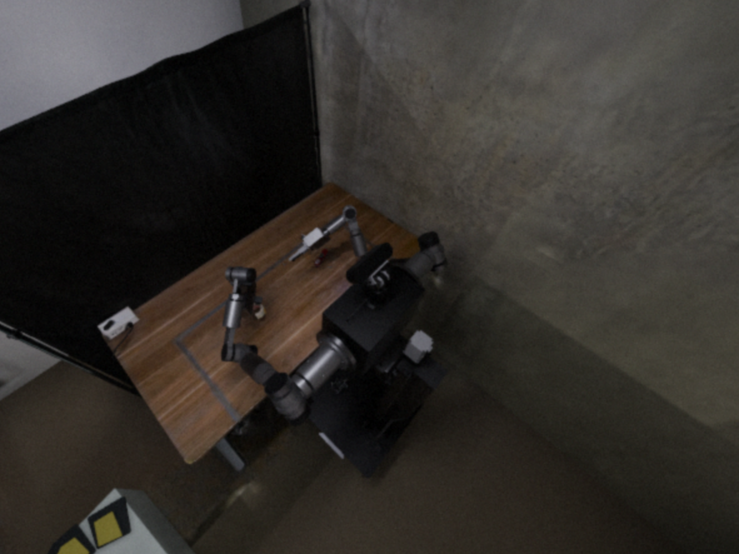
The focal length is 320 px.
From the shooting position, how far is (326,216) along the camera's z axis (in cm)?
185.7

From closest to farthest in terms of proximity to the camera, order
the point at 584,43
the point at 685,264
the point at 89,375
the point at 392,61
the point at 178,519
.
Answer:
1. the point at 584,43
2. the point at 685,264
3. the point at 392,61
4. the point at 178,519
5. the point at 89,375

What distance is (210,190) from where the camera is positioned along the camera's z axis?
135.6 centimetres

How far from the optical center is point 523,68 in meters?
1.101

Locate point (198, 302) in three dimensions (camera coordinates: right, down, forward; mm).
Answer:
(-828, 117, 1434)

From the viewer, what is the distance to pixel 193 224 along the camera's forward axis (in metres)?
1.374

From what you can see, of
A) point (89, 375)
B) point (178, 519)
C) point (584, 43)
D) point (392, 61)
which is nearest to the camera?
point (584, 43)

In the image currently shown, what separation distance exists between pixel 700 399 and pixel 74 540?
8.677 feet

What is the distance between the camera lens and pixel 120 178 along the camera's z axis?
1.015 metres

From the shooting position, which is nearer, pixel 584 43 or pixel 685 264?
pixel 584 43

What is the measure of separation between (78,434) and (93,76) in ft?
6.561

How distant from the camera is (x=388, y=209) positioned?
1.866m

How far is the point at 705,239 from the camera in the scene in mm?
1098

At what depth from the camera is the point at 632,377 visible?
1.531 m

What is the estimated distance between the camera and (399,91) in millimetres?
1403

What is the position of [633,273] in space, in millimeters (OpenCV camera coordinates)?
(901, -15, 1277)

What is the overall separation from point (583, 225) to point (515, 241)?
254mm

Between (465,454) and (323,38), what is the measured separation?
238.7 centimetres

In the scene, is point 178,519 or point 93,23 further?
point 178,519

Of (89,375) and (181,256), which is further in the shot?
(89,375)

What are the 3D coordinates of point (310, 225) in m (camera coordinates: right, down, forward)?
(-0.358, -0.293, 1.802)

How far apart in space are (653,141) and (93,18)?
2.086 meters

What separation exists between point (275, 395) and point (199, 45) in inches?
72.96
